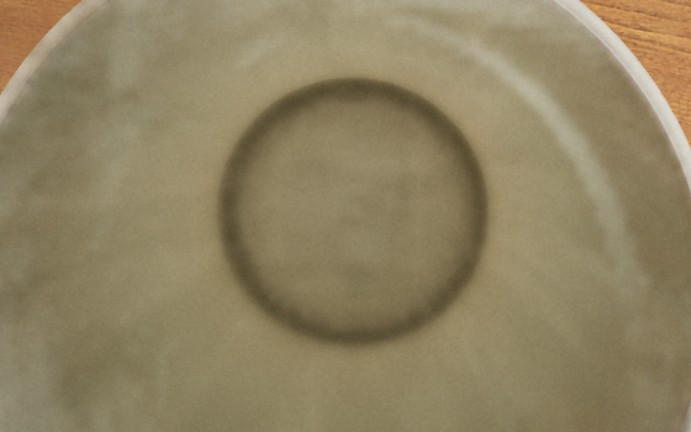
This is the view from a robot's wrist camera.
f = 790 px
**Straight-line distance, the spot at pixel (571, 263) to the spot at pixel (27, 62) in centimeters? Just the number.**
7.5

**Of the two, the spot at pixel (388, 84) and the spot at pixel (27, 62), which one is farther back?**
spot at pixel (388, 84)

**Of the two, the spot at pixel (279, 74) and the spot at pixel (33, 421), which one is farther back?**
spot at pixel (279, 74)

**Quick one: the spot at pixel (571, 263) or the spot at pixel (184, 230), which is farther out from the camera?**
spot at pixel (184, 230)

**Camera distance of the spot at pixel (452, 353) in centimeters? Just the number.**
14.1

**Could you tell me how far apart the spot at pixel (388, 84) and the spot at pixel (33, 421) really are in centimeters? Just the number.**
9.2

